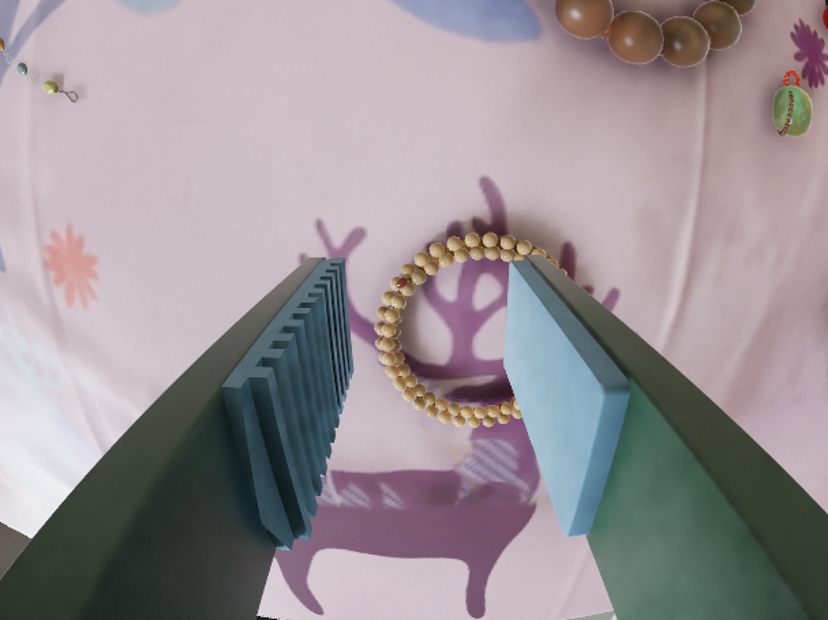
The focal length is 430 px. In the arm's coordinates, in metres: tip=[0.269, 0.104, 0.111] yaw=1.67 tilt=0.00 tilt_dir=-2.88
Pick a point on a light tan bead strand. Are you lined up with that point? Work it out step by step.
Light tan bead strand: pixel (437, 250)
Going straight down, the gripper lands at: (424, 264)
Error right in the picture ≈ 0.003 m
Error up in the picture ≈ 0.005 m
Picture right, in the arm's axes = (cos(yaw), sin(yaw)) = (cos(1.67), sin(1.67)) = (-0.099, 0.995)
Picture up, in the arm's axes = (-sin(yaw), cos(yaw)) = (-0.995, -0.099)
Move = error right × picture right + error up × picture up = 0.003 × (-0.099, 0.995) + 0.005 × (-0.995, -0.099) = (-0.005, 0.002) m
Target = tip + move = (0.269, 0.104) + (-0.005, 0.002) = (0.264, 0.106) m
Length of the move = √((-0.005)² + 0.002²) = 0.005 m
Lined up (within 0.02 m)? 0.005 < 0.02, so yes
